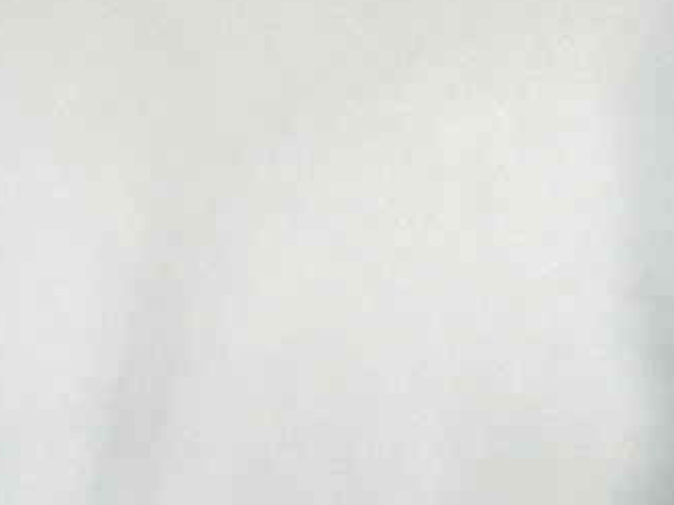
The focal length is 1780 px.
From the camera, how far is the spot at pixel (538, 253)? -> 0.062 m
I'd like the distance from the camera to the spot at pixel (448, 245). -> 0.063 m
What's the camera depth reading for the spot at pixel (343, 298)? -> 0.064 m
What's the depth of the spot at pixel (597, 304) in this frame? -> 0.061 m
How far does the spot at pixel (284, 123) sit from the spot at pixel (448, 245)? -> 0.008 m
